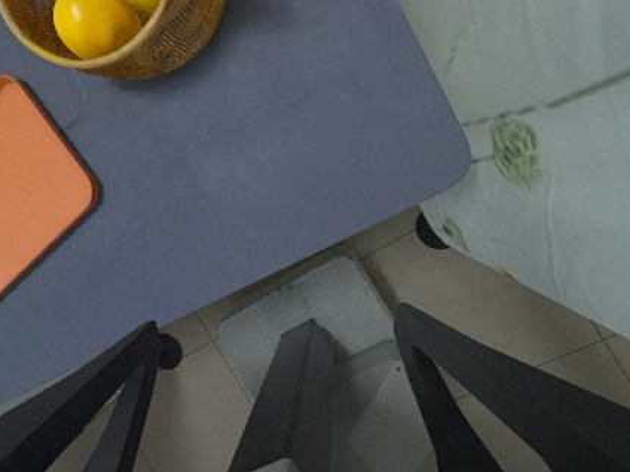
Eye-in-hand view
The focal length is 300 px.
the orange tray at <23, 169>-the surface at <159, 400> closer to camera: orange tray at <23, 169>
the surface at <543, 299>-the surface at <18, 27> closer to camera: surface at <18, 27>
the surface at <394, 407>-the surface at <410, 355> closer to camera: surface at <410, 355>
